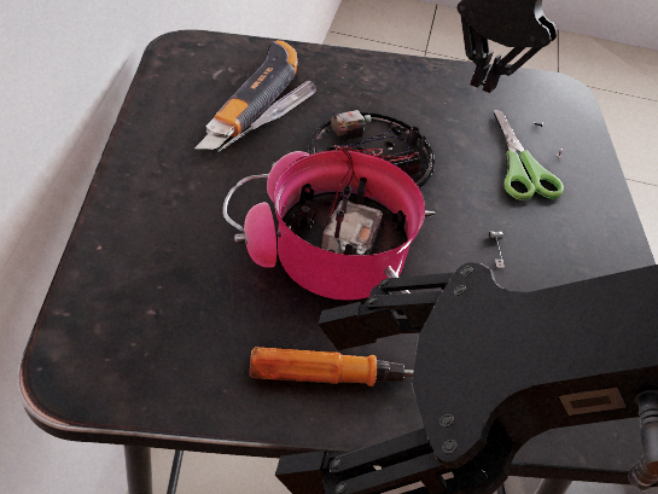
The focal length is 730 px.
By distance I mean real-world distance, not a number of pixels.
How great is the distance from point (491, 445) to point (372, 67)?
0.601 m

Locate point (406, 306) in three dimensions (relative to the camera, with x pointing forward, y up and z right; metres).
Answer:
(0.294, -0.024, 0.031)

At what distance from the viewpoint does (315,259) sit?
1.741 ft

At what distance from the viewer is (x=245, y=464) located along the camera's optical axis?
1.226m

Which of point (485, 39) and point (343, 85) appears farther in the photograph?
point (343, 85)

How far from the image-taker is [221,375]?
1.653ft

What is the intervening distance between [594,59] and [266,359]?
6.766 ft

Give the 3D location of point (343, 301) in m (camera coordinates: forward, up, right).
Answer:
(0.560, -0.042, 0.011)

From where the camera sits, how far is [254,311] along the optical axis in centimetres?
54.4

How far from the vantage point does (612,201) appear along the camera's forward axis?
67.4cm

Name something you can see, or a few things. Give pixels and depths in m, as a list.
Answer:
- green scissors [540,172]: 0.681 m
- orange screwdriver [329,373]: 0.496 m
- pink alarm clock [380,203]: 0.611 m
- clear tester screwdriver [278,106]: 0.697 m

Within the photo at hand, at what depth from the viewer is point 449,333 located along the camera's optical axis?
0.265m

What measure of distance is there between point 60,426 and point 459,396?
0.318 metres

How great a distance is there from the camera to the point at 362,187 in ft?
1.949

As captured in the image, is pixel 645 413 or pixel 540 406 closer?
pixel 645 413

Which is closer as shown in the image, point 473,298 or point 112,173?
point 473,298

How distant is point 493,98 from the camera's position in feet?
2.521

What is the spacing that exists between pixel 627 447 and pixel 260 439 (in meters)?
0.251
